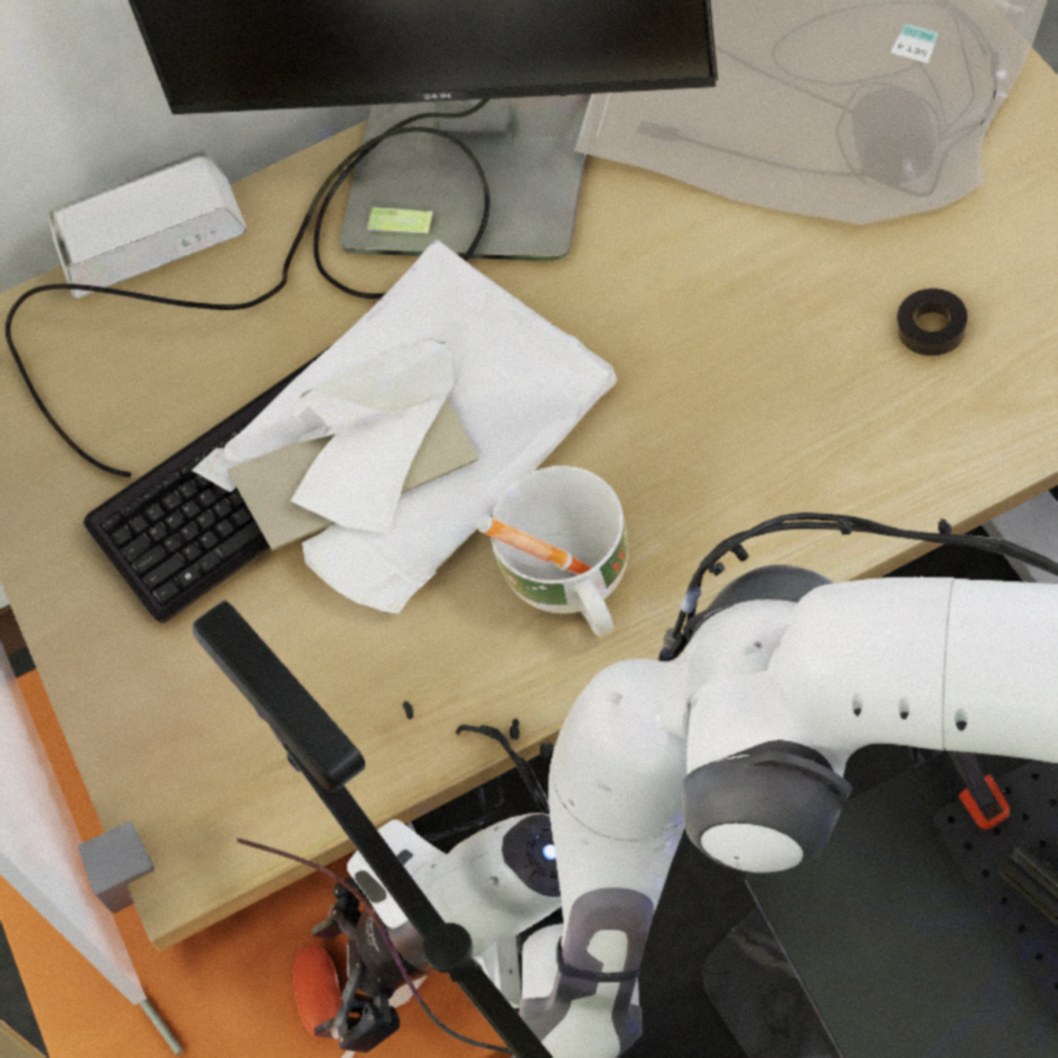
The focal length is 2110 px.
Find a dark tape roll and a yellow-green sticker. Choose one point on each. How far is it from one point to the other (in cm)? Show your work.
Dark tape roll: at (956, 325), depth ≈ 197.9 cm
Yellow-green sticker: at (376, 216), depth ≈ 215.3 cm
Offset in the image plane ≈ 57.1 cm
Depth offset = 215.3 - 197.9 = 17.4 cm
Straight-line distance = √(offset in the image plane² + depth offset²) = √(57.1² + 17.4²) = 59.7 cm
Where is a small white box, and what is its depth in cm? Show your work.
Location: (141, 226)
Edge pixels: (59, 255), (231, 188)
Span in pixels = √((231 - 59)² + (255 - 188)²) = 185 px
Actual span ≈ 18.8 cm
Distance = focal length · actual span / span in pixels = 2110 · 18.8 / 185 = 214.4 cm
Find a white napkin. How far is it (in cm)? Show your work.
Location: (385, 424)
Edge pixels: (321, 515), (395, 347)
Span in pixels = √((395 - 321)² + (515 - 347)²) = 184 px
Actual span ≈ 16.9 cm
Distance = focal length · actual span / span in pixels = 2110 · 16.9 / 184 = 193.8 cm
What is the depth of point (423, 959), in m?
1.740
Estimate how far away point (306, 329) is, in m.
2.112
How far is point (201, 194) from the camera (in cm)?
214.3
